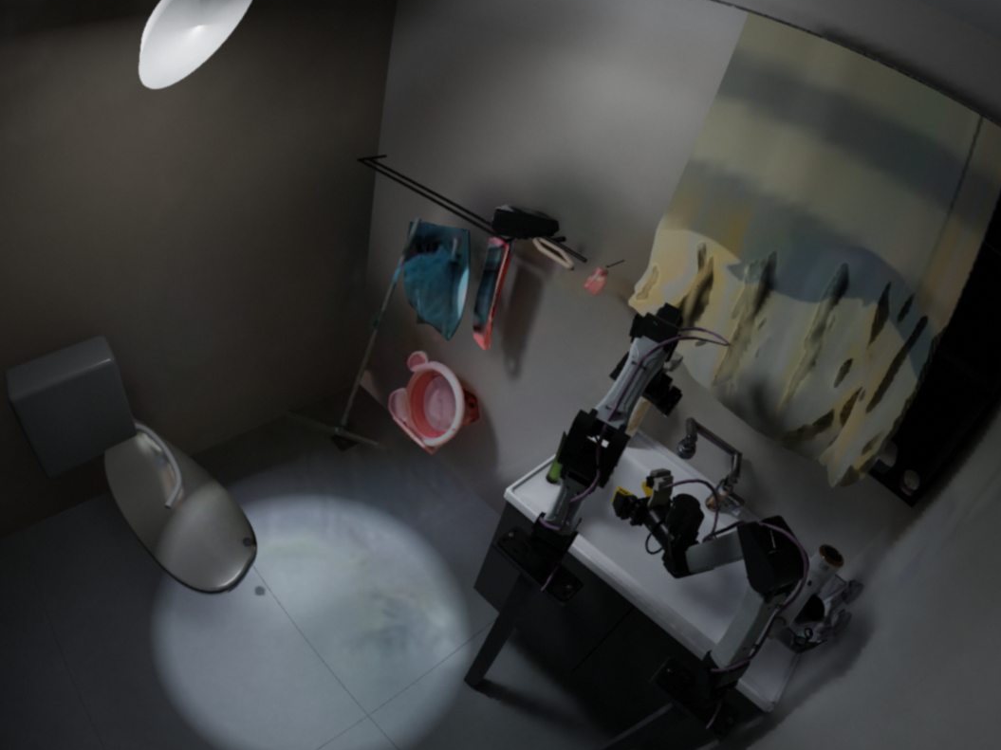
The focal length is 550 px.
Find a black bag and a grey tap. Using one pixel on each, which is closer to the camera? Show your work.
Black bag: at (529, 219), depth ≈ 150.8 cm
Grey tap: at (682, 450), depth ≈ 125.2 cm
Compare the depths: 125.2 < 150.8
Closer: grey tap
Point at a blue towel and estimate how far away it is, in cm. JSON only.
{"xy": [428, 254], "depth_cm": 177.3}
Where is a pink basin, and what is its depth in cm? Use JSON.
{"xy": [433, 413], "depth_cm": 209.2}
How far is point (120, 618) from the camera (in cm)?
150.0
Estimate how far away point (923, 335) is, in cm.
72.7
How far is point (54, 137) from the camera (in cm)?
114.2
